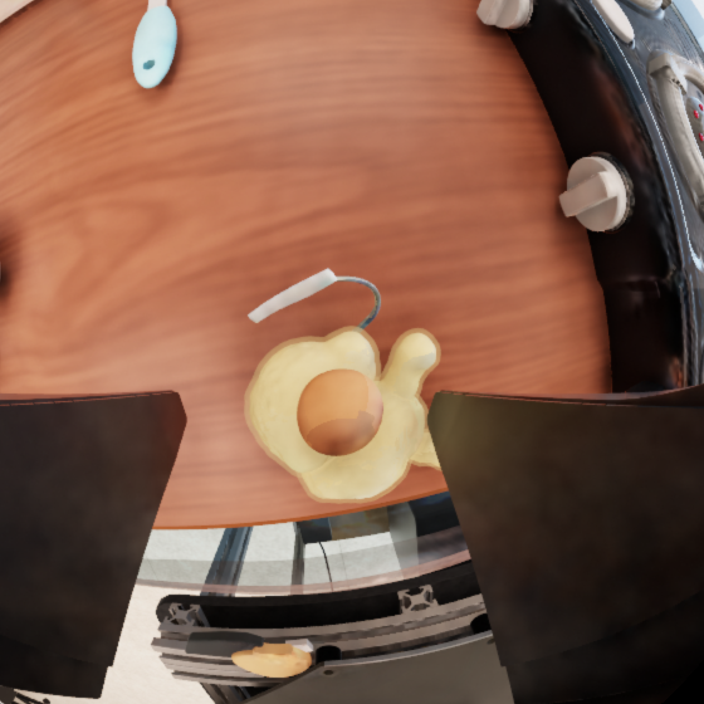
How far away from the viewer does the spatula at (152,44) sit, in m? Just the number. 0.086
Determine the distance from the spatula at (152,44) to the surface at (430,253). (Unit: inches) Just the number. 5.4
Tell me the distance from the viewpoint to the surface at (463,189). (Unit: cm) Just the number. 11.6
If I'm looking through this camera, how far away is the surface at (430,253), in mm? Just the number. 119
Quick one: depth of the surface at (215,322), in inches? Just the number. 4.5
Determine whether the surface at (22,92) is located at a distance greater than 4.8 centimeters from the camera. yes
